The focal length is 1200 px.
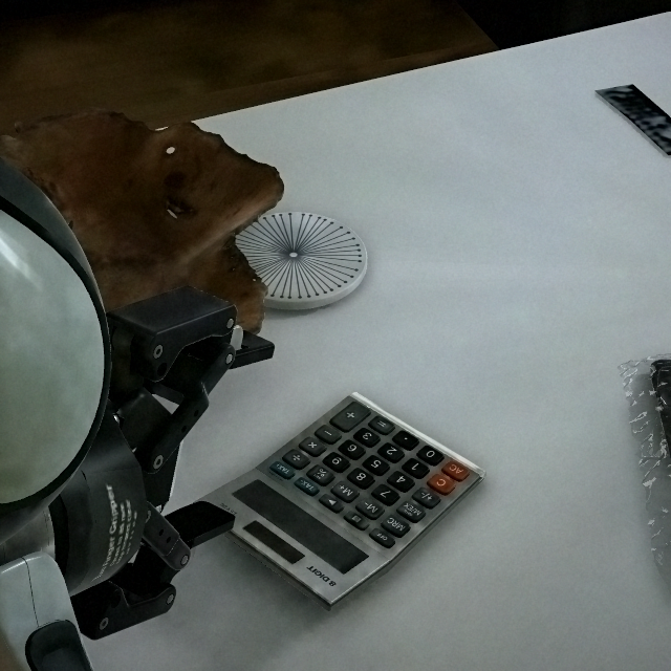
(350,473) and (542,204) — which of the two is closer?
(350,473)

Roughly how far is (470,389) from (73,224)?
30.0 cm

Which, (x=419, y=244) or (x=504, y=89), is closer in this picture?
(x=419, y=244)

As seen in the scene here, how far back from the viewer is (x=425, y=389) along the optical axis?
0.749m

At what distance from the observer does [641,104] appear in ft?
3.299

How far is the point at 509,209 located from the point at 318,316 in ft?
0.619

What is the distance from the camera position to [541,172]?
0.931 metres

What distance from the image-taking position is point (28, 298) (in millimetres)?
269

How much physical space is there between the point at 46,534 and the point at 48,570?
1.2cm

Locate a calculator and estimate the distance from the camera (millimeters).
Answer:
[374, 488], 669 millimeters

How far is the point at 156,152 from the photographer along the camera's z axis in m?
0.859

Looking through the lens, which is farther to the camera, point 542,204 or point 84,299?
point 542,204

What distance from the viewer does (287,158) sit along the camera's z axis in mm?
938

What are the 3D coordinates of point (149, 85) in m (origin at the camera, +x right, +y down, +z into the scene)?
(-0.379, -0.510, 2.443)

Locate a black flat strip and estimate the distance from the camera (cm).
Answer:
(635,111), 99.7 cm

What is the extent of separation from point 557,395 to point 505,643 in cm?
18.8

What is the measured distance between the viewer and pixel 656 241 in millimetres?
868

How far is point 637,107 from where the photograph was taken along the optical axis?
39.43 inches

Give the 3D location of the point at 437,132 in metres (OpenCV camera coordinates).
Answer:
(0.083, -0.164, 0.971)
